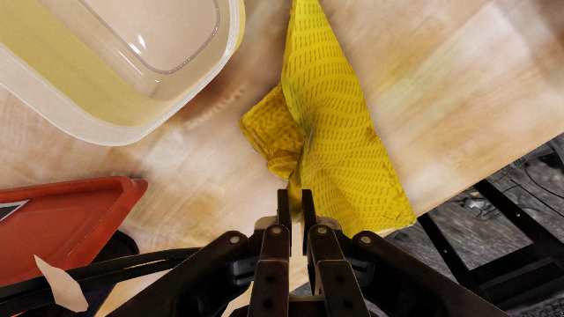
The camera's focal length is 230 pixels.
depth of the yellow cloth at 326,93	14.4 centimeters
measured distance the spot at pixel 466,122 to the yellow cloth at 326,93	12.5 centimeters
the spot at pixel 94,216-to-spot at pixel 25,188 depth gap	3.6 centimeters
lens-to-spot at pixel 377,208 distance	20.6 centimeters
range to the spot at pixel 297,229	24.6 centimeters
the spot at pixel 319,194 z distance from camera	18.0 centimeters
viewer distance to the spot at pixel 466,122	18.3 centimeters
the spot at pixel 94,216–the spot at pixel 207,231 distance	10.1 centimeters
